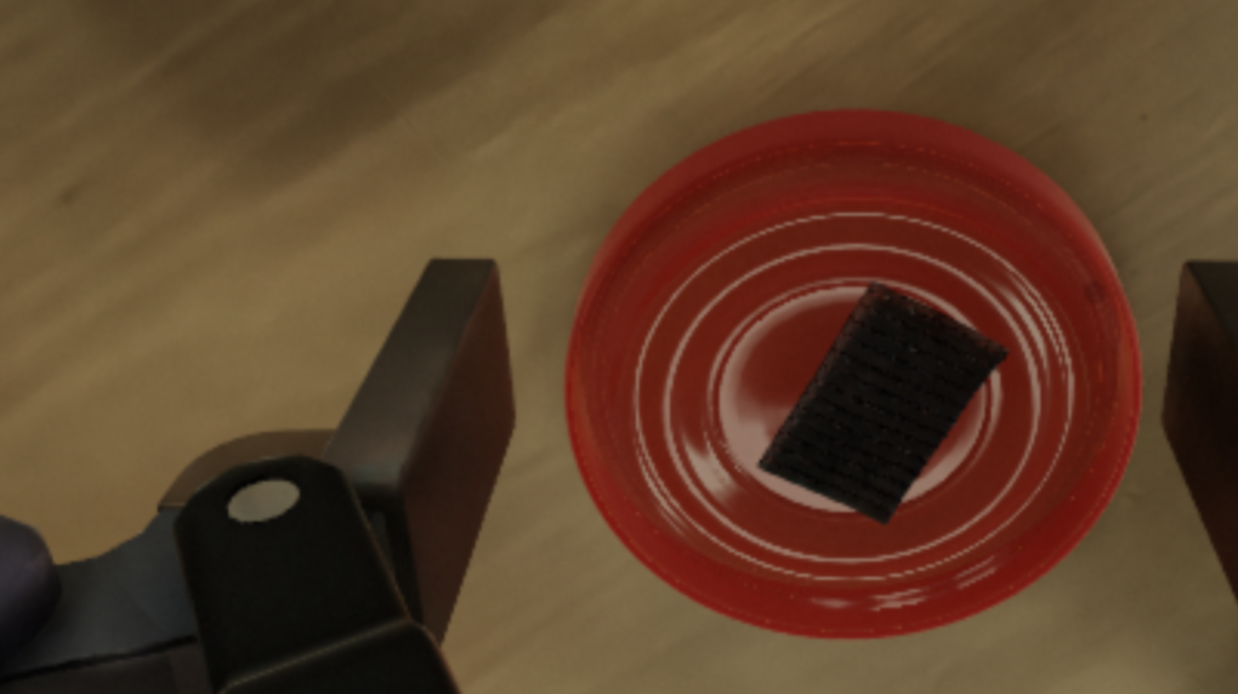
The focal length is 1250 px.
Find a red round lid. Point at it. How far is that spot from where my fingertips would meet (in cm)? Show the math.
Where the fingertips would meet: at (837, 310), depth ~ 14.2 cm
Red round lid: at (804, 445), depth ~ 20.2 cm
Forward = object depth - fingertip depth = 20.2 - 14.2 = 6.0 cm
Right of the fingertips ~ -0.3 cm
Down from the fingertips ~ 2.6 cm
Total distance = sqrt(forward**2 + right**2 + down**2) = sqrt(6.0**2 + (-0.3)**2 + 2.6**2) = 6.5 cm
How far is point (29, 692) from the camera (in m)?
0.082
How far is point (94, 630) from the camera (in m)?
0.085
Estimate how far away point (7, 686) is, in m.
0.081
